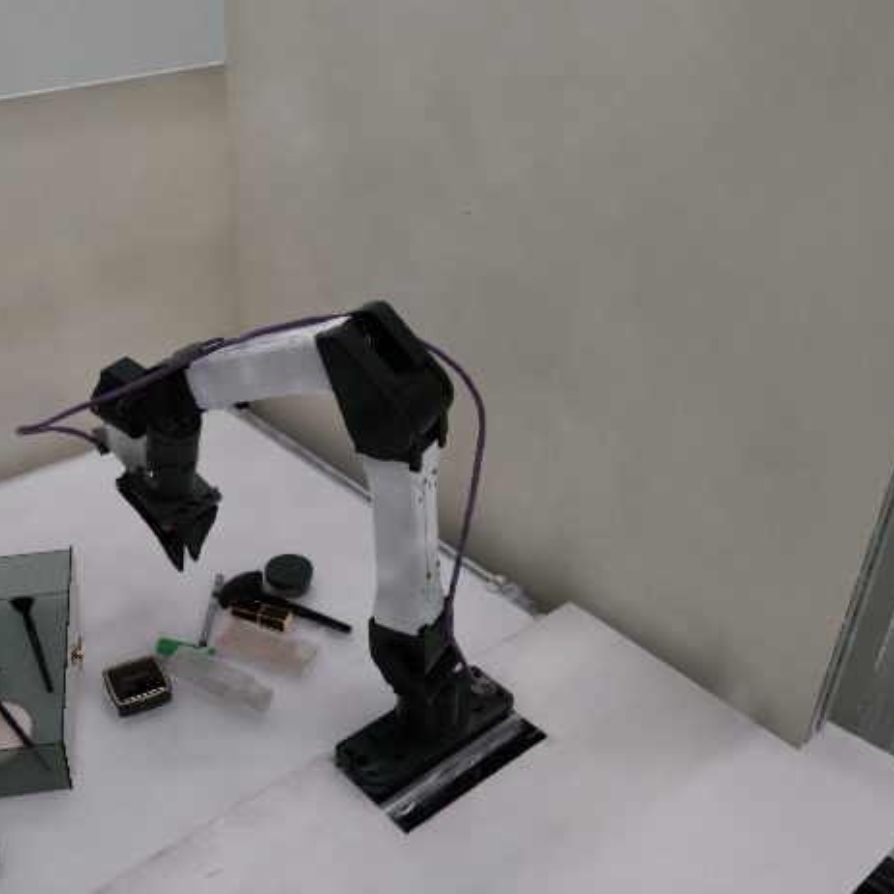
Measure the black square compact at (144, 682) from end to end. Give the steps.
Real size ≈ 7.0 cm
Edge pixels: (108, 697), (167, 674)
Apparent size = sqrt((167 - 108)^2 + (697 - 674)^2) = 63 px
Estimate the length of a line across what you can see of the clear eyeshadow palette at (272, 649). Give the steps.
Real size ≈ 12.8 cm
Edge pixels: (216, 631), (314, 663)
Apparent size = sqrt((314 - 216)^2 + (663 - 631)^2) = 103 px
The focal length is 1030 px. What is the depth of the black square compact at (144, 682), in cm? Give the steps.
Depth = focal length * real size / apparent size = 1030 * 7.0 / 63 = 114.4 cm
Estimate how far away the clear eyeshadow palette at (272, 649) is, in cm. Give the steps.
Depth = focal length * real size / apparent size = 1030 * 12.8 / 103 = 128.0 cm
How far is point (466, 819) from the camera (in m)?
1.01
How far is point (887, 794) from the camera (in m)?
1.03
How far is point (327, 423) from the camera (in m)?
1.62
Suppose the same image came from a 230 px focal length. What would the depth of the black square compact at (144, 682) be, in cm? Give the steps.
Depth = focal length * real size / apparent size = 230 * 7.0 / 63 = 25.6 cm
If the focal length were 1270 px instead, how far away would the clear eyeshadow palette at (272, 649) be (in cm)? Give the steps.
Depth = focal length * real size / apparent size = 1270 * 12.8 / 103 = 157.8 cm
